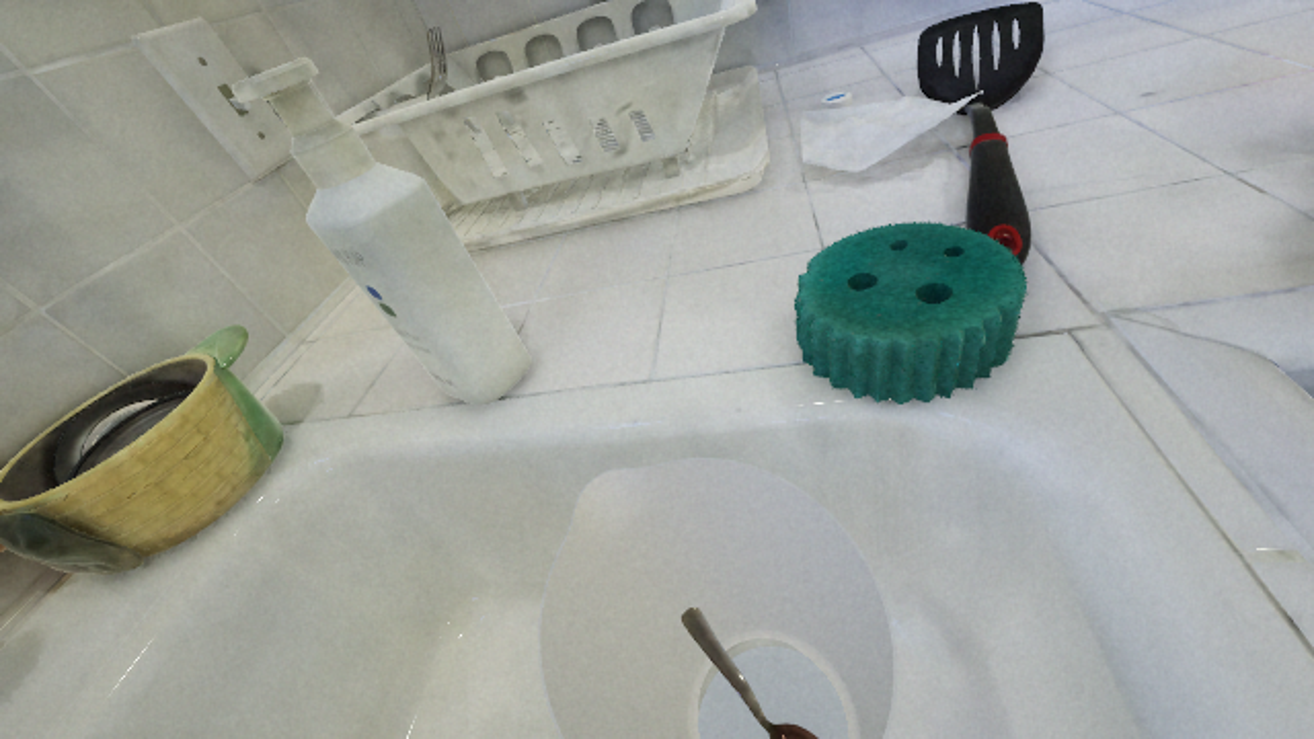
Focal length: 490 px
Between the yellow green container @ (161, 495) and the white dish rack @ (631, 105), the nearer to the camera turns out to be the yellow green container.
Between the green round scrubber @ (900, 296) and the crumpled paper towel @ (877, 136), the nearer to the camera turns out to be the green round scrubber.
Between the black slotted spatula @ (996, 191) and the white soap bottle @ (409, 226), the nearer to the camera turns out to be the white soap bottle.
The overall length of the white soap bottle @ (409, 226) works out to 0.138 metres.
